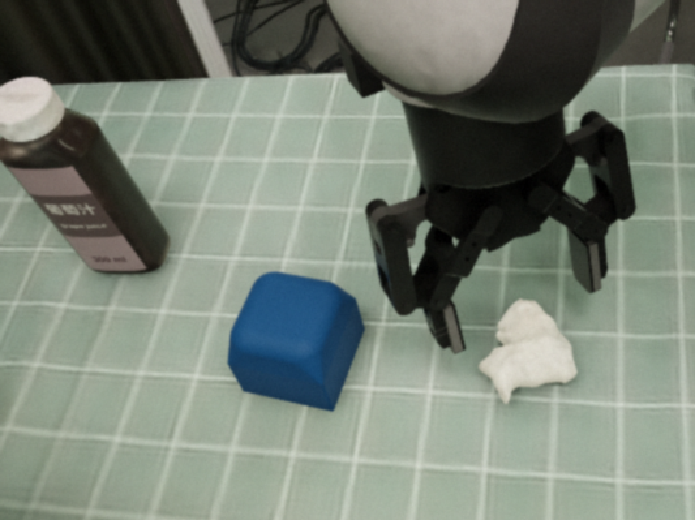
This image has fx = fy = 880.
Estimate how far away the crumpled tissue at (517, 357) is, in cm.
55.8
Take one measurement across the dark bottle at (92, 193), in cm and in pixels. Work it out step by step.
Real size ≈ 6.3 cm
Opposite edges: (51, 222), (128, 170)
Size in pixels = √((128 − 51)² + (222 − 170)²) = 93 px
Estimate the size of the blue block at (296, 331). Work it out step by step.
Real size ≈ 8.1 cm
Opposite edges: (281, 399), (309, 277)
Size in pixels = √((309 − 281)² + (399 − 277)²) = 125 px
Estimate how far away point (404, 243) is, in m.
0.435
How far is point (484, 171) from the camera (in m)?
0.403
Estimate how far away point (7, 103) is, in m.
0.517
